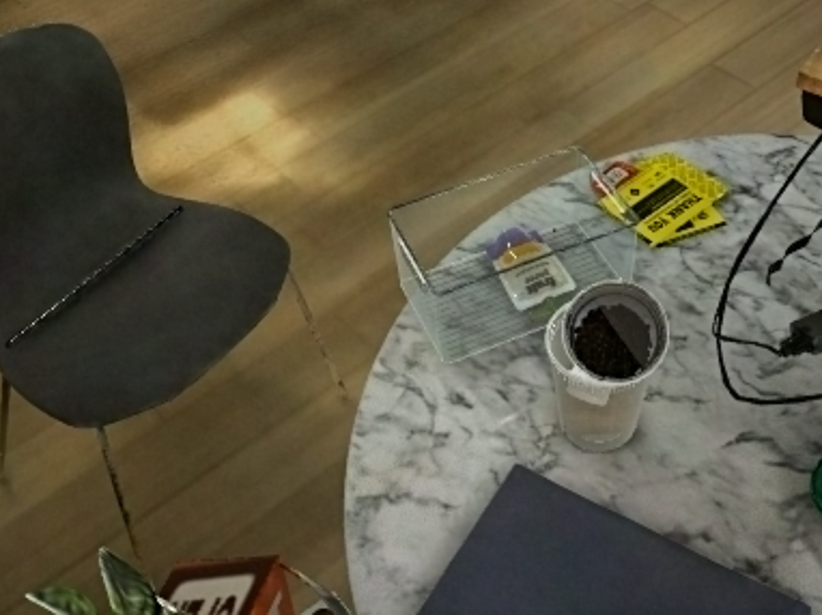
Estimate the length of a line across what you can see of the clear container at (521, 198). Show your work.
Actual size ≈ 28.3 cm
Opposite edges: (404, 290), (636, 213)
Apparent size = sqrt((636 - 404)^2 + (290 - 213)^2) = 244 px
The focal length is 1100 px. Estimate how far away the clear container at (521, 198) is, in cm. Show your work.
Depth = focal length * actual size / apparent size = 1100 * 28.3 / 244 = 127.6 cm
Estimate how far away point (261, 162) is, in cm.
265.8
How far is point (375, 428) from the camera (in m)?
1.205
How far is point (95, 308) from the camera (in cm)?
177.2
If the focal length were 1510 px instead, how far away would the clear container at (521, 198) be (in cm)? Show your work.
Depth = focal length * actual size / apparent size = 1510 * 28.3 / 244 = 175.1 cm
